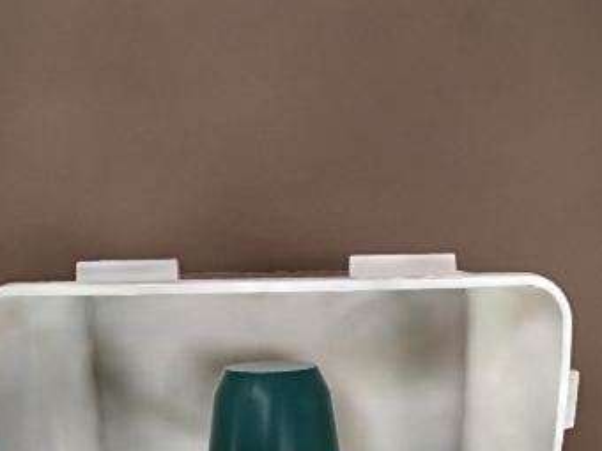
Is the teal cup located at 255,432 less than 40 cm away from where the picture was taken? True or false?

true

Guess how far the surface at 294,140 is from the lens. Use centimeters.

28.2

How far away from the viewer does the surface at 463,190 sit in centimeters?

28.3

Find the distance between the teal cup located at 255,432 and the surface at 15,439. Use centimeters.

10.2

